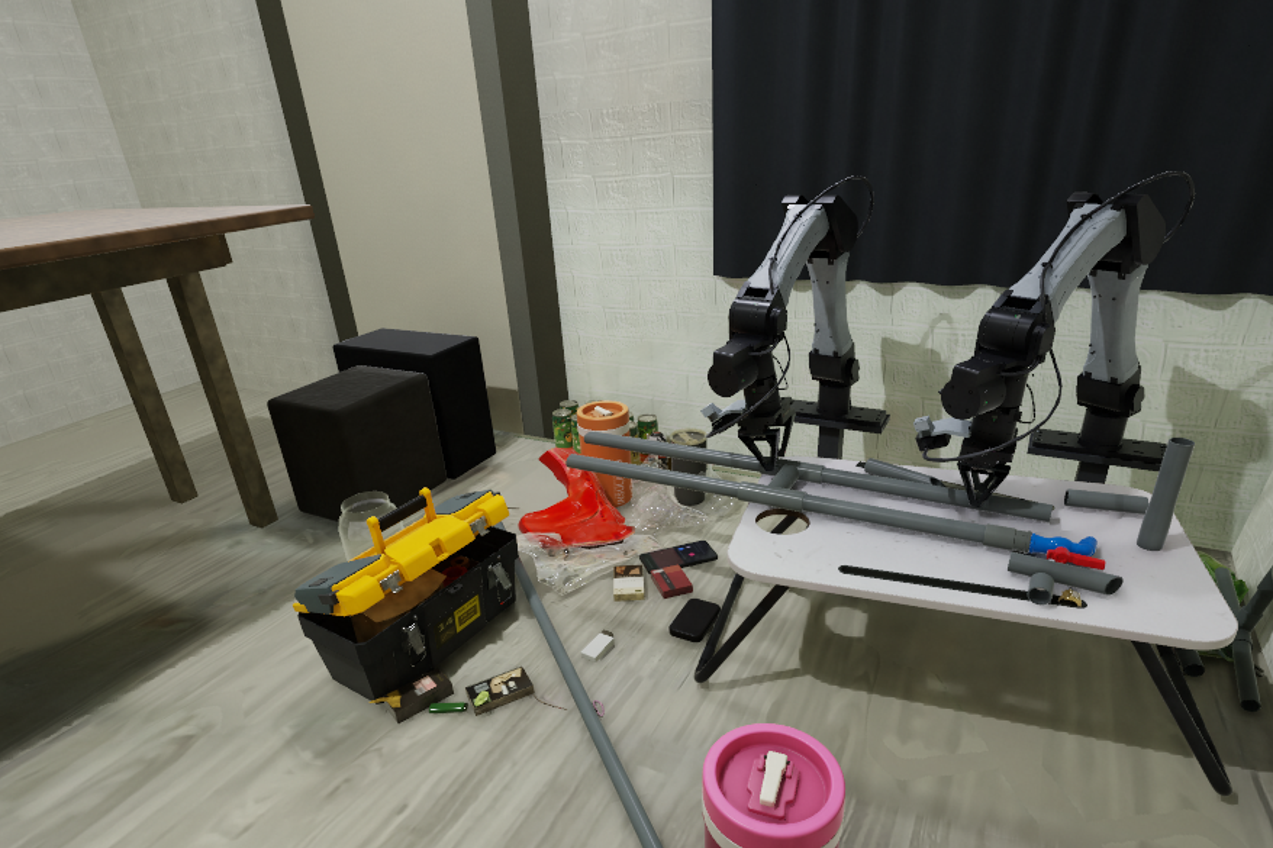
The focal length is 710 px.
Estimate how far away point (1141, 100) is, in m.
1.140
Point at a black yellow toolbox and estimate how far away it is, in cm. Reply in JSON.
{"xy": [457, 622], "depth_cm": 122.7}
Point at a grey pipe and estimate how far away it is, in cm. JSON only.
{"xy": [1156, 510], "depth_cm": 93.8}
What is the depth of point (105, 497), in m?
1.936
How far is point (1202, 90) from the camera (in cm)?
111.4
